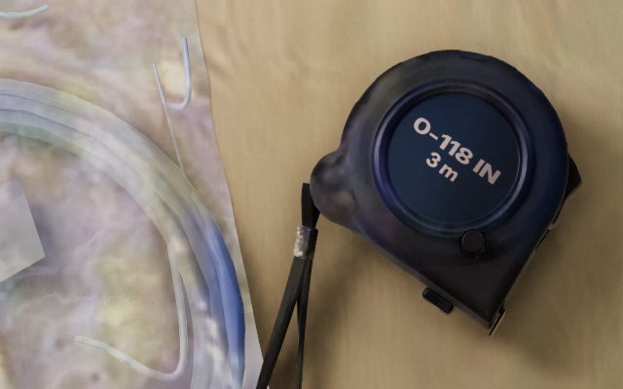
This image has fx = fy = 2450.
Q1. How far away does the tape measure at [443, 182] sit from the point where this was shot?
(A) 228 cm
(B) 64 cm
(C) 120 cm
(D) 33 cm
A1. (B)

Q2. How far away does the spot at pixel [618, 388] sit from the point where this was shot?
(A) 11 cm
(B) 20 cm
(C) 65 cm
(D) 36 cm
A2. (C)

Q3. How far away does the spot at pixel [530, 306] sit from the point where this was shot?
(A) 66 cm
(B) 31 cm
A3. (A)

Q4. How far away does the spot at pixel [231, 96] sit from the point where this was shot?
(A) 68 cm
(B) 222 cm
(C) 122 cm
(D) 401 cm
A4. (A)

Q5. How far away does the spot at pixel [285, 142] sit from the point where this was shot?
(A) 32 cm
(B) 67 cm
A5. (B)

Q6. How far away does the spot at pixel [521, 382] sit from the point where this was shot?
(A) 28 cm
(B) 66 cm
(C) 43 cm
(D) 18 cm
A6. (B)

